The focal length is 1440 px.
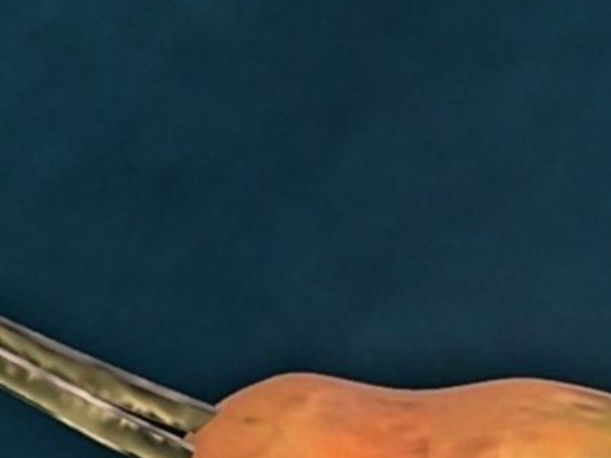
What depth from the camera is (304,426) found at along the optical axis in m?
0.112

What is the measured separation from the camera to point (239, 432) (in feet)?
0.370

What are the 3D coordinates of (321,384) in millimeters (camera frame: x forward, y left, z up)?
(121, -1, -13)

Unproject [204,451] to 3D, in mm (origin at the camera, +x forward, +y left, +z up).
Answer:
(114, 8, -18)

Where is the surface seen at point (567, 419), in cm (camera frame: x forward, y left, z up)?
(11.0, -2.0, -1.5)

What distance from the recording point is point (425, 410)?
0.118 meters

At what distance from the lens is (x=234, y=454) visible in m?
0.110

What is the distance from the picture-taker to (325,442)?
0.110 metres

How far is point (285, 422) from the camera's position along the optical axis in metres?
0.113

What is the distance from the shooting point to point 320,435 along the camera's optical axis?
11.1 cm

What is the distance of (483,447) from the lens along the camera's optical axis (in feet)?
0.350

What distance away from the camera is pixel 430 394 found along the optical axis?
0.404 feet
